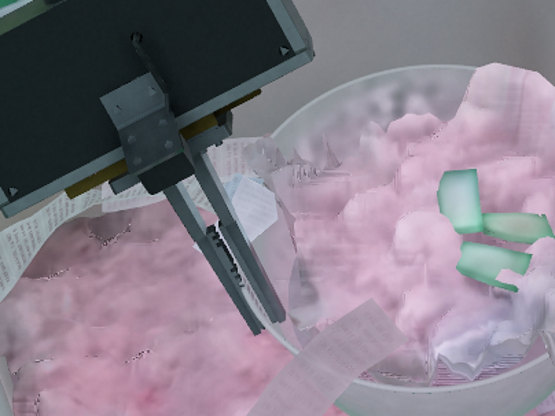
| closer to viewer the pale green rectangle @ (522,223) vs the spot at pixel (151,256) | the pale green rectangle @ (522,223) |
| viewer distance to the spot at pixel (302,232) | 1.38m |
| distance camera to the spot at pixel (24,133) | 1.34m |
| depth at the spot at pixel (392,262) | 1.39m |
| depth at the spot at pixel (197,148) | 1.34m |
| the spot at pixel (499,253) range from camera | 1.38m |
